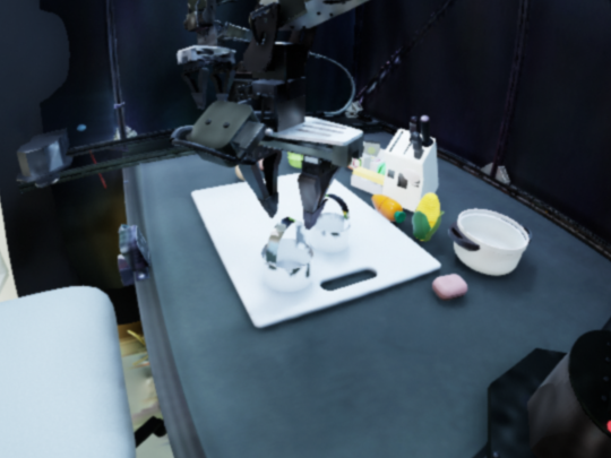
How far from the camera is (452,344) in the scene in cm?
37.7

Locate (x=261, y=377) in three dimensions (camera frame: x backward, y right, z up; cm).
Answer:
(-33.5, -4.2, -14.4)

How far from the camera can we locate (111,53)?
779mm

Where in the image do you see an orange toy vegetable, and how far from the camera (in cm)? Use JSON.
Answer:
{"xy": [380, 201], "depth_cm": 60.1}

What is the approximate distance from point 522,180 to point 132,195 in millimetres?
817

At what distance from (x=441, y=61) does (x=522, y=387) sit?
80.7cm

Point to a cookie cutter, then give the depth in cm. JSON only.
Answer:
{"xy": [268, 256], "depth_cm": 41.5}

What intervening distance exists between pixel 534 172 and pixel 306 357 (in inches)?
25.15

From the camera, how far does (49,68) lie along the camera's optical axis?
779mm

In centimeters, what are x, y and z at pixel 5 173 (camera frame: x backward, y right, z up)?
(-83.8, -89.9, 17.3)

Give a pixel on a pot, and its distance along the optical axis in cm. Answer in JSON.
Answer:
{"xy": [476, 245], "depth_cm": 46.6}

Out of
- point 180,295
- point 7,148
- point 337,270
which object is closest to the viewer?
point 180,295

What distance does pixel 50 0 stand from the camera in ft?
2.239

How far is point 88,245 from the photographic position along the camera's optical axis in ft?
3.402

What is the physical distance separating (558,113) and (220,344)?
72.9cm

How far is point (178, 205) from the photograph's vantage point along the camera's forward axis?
24.65 inches

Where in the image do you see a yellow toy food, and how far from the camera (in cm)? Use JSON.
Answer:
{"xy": [426, 215], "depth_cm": 52.8}

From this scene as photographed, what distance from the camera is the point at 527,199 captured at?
2.269ft

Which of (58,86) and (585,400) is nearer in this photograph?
(585,400)

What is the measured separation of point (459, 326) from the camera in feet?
1.317

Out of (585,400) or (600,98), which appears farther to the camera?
(600,98)
